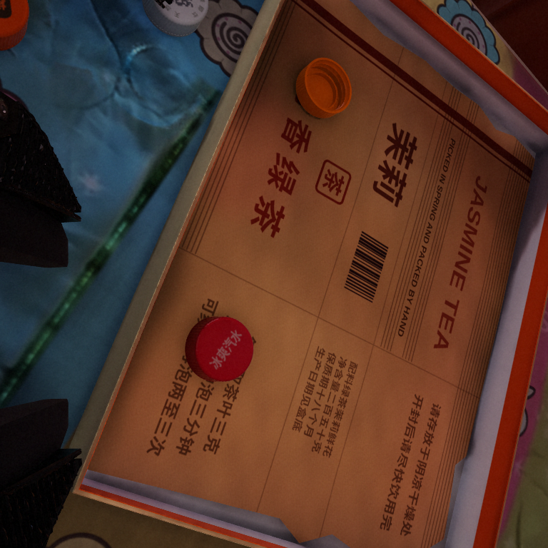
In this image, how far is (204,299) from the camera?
280mm

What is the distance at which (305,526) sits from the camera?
0.964 feet

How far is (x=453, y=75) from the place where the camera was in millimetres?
378

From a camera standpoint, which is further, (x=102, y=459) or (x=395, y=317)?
(x=395, y=317)

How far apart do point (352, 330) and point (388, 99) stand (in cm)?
14.3

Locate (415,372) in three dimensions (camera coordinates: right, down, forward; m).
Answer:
(0.083, 0.057, 0.341)

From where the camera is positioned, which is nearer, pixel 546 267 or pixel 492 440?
pixel 492 440

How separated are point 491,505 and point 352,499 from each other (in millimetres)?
83

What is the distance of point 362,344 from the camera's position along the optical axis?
1.063ft

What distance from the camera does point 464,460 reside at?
356 millimetres

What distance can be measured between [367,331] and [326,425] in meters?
0.058

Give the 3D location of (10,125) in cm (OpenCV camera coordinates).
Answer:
(-6.6, -3.7, 14.5)

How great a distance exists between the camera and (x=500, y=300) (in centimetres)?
38.4

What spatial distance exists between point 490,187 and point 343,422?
0.193 meters

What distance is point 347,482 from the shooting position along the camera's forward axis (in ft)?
1.019

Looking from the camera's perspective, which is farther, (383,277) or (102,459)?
(383,277)

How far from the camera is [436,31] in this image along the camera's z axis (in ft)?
1.144
